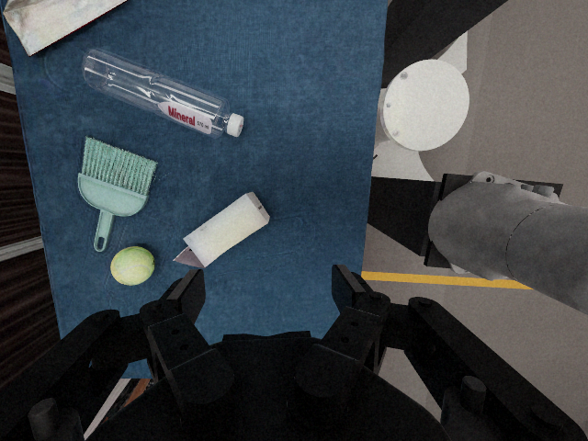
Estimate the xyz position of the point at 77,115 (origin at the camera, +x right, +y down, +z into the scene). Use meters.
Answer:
(-0.365, -0.176, 0.392)

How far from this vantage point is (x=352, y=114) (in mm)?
416

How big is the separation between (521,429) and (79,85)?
58.4 cm

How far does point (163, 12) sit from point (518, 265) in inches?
23.92

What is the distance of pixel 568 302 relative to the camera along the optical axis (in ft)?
0.892

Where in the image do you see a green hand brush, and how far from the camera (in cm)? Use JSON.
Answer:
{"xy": [114, 200], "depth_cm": 41.8}

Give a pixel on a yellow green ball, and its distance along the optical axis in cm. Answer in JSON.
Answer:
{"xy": [135, 263], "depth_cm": 39.3}

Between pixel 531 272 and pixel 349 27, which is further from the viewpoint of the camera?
pixel 349 27

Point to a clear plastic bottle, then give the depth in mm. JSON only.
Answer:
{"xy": [195, 109], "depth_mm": 345}

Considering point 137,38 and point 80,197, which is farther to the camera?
point 80,197

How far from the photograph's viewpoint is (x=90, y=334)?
82 mm

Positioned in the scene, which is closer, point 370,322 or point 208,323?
point 370,322

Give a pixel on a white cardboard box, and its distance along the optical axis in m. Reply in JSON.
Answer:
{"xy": [245, 213], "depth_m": 0.380}

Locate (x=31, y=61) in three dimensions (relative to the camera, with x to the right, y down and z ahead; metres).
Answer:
(-0.424, -0.257, 0.372)

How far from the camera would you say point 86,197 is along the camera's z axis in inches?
16.32

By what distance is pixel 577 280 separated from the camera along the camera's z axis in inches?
9.83

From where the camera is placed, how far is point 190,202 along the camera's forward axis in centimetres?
43.1

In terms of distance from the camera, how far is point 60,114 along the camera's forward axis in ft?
1.279

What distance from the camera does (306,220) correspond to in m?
0.449

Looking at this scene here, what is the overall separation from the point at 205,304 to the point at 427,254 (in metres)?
0.434

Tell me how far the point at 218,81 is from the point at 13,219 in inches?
28.94
